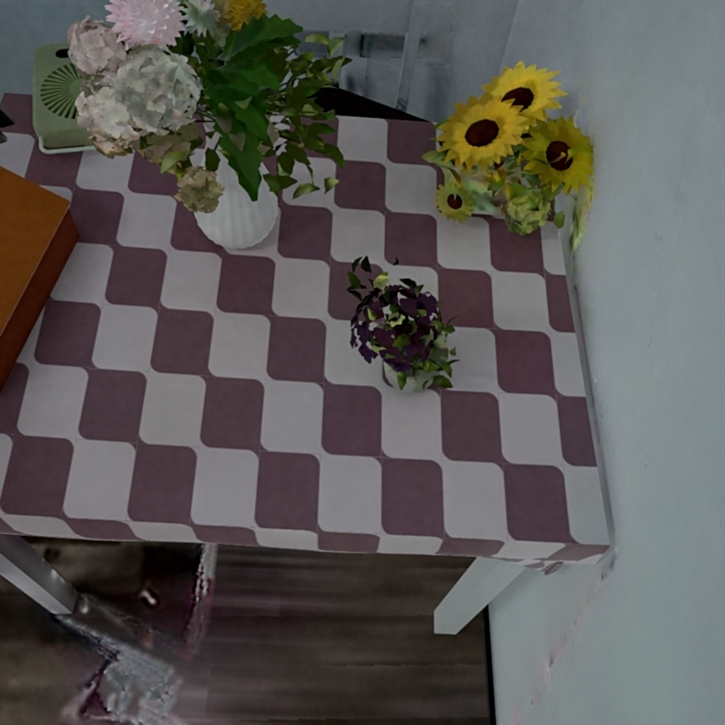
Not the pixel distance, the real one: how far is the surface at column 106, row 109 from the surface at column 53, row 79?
It's about 45.3 cm.
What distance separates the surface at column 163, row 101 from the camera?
Somewhere near 71.4 cm.
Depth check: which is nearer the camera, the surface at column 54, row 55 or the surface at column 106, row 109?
The surface at column 106, row 109 is in front.
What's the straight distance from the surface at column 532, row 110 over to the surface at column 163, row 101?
That's roughly 47.3 cm.
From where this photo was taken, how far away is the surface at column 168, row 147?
78.0 cm from the camera.
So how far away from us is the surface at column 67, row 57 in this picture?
The surface at column 67, row 57 sits about 111.5 cm away.
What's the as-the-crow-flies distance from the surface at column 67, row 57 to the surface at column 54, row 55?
Looks like 2.0 cm.
